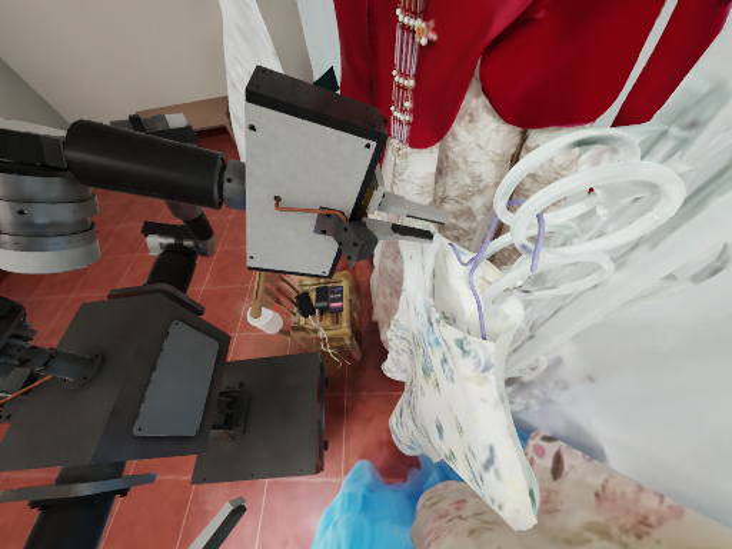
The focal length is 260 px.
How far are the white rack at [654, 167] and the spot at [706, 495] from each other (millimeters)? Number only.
593
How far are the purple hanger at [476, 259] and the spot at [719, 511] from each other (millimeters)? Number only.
564
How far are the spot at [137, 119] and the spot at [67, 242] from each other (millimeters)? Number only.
361
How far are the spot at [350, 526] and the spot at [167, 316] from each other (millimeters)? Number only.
546
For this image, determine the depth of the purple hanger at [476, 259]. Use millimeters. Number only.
261
